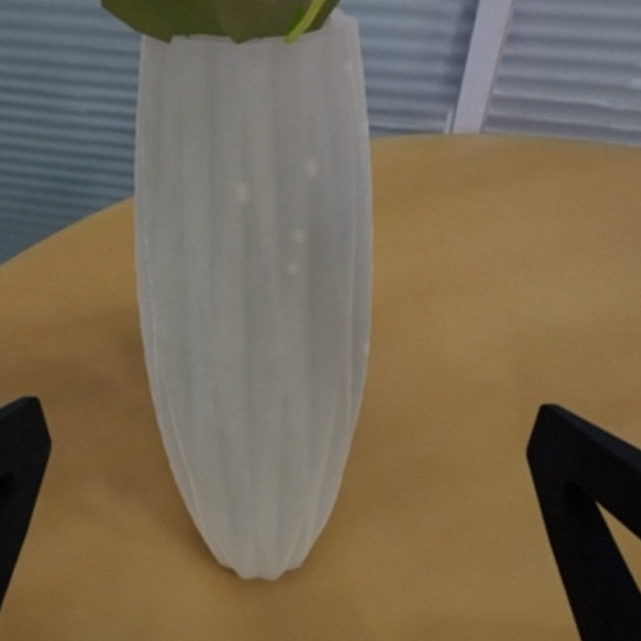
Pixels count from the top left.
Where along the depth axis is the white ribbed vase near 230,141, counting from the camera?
10.8 centimetres
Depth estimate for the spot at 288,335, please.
13.5 centimetres
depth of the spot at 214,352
13.7 centimetres
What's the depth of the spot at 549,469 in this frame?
10.8 centimetres
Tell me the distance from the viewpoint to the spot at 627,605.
9.3 centimetres
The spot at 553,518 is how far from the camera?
10.6 centimetres
